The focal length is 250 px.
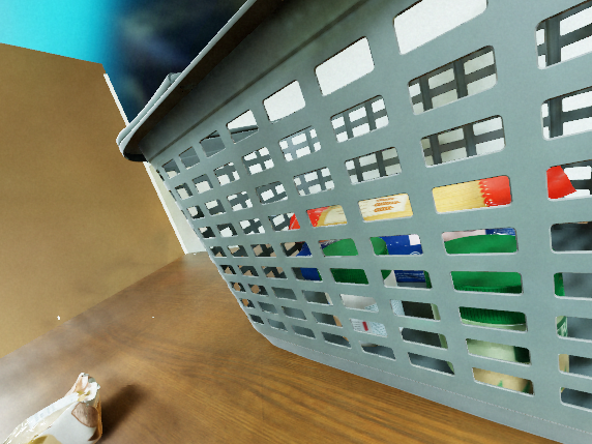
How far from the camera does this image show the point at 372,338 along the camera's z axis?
183 millimetres

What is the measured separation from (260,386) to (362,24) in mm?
303

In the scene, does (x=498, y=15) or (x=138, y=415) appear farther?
(x=138, y=415)

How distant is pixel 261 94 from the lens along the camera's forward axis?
0.138 meters

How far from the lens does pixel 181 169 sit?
21.8 cm

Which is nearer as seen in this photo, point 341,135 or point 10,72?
point 341,135

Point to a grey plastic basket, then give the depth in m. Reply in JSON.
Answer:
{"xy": [317, 25], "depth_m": 0.107}

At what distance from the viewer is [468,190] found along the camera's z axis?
9.92 inches

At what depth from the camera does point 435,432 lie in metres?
0.173

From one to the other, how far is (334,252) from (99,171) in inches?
35.35

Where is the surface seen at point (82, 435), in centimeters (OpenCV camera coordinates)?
(-20.4, 20.3, 22.8)

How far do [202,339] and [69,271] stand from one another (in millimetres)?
619

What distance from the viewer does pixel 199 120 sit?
0.569ft

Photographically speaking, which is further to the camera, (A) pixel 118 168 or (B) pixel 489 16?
(A) pixel 118 168

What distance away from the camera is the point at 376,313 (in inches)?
6.62

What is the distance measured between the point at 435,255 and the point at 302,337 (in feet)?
0.527

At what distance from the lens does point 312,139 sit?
16.88 inches

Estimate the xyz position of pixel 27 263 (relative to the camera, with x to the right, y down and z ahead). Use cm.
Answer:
(-71.6, 11.2, 64.4)
